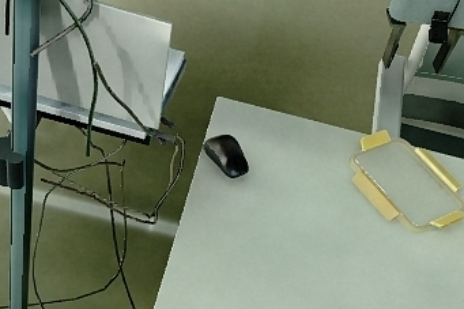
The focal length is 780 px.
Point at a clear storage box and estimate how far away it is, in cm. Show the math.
Pixel: (395, 179)
Endpoints: (361, 140), (447, 225)
Apparent size = √((447 − 361)² + (225 − 140)²) = 121 px
Physical size ≈ 22.5 cm
Depth = focal length × physical size / apparent size = 780 × 22.5 / 121 = 145.0 cm
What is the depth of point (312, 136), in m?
1.456
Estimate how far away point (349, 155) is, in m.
1.439
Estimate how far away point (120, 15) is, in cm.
97.2
